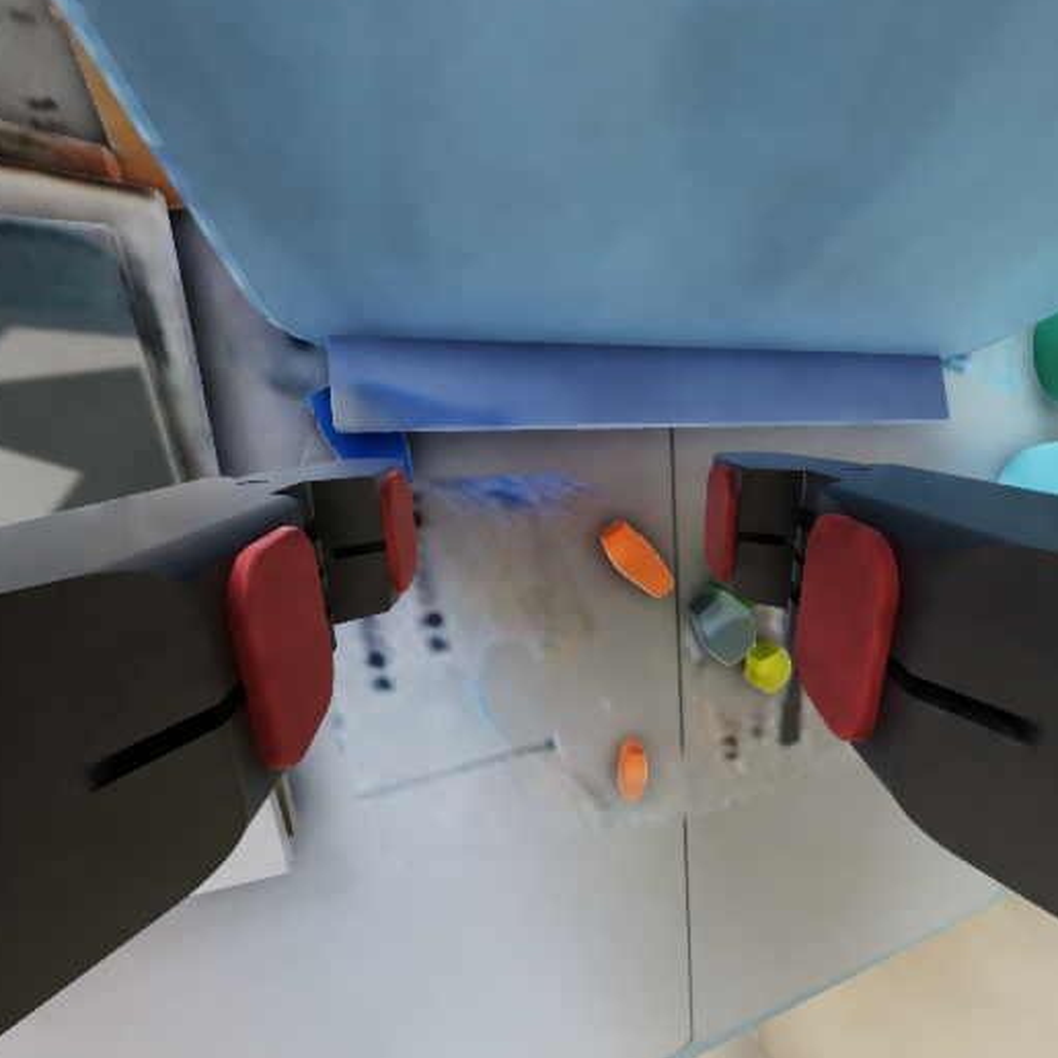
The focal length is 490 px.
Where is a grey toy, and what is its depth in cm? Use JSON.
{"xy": [711, 611], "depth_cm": 24.9}
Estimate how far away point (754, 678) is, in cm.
27.3
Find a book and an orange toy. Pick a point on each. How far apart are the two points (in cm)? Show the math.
Book: pixel (17, 192), depth ≈ 13.9 cm
Orange toy: pixel (641, 561), depth ≈ 22.9 cm
Offset across the image ≈ 21.8 cm
Depth offset = 22.9 - 13.9 = 9.0 cm
Distance = sqrt(offset across the image^2 + depth offset^2) = sqrt(21.8^2 + 9.0^2) = 23.6 cm
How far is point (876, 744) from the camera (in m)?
0.071
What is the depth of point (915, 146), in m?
0.111
